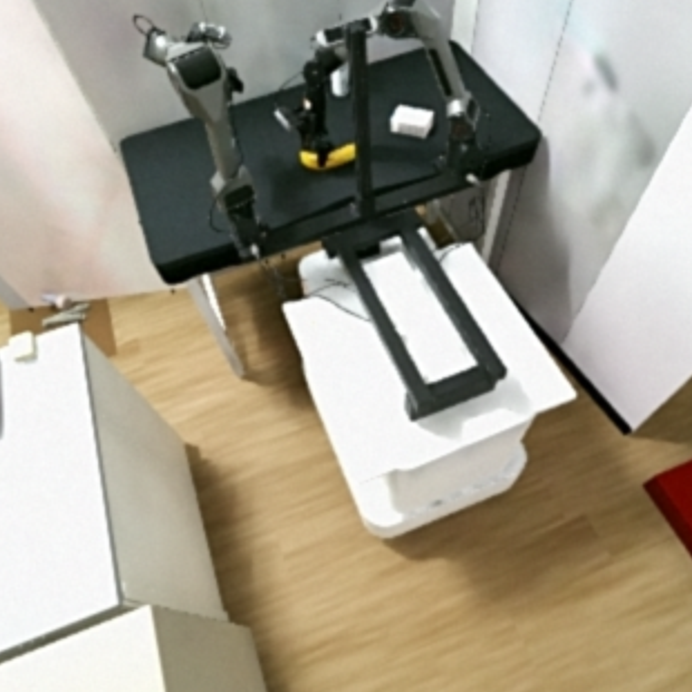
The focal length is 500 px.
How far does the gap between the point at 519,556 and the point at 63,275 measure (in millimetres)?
2092

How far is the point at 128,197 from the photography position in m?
1.874

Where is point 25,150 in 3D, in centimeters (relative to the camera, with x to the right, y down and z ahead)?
(-103.0, -61.6, 169.3)

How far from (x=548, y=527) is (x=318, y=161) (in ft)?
4.479

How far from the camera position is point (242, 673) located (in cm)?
125.0

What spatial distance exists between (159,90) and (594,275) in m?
1.481

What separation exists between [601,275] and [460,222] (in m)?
0.815

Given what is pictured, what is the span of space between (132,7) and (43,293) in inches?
49.92

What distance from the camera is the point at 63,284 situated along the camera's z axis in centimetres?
219.6

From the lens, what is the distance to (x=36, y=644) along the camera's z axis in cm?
93.3

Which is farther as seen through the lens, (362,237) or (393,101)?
(393,101)

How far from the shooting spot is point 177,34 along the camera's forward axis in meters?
1.550

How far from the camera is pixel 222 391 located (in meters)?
2.005

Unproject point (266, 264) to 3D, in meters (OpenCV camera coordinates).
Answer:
(-0.366, -0.362, 2.364)

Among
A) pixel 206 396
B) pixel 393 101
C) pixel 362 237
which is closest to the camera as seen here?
pixel 362 237

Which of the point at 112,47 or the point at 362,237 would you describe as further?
the point at 112,47

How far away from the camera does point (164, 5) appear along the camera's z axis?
1.487 meters

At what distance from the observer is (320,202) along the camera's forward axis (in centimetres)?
146.2

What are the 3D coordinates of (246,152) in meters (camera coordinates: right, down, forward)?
(-0.304, -0.581, 1.607)

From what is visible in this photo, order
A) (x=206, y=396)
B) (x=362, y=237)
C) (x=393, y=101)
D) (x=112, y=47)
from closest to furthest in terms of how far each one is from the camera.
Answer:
(x=362, y=237) < (x=112, y=47) < (x=393, y=101) < (x=206, y=396)

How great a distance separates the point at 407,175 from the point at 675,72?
0.650 m

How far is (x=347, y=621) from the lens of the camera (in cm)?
149.8
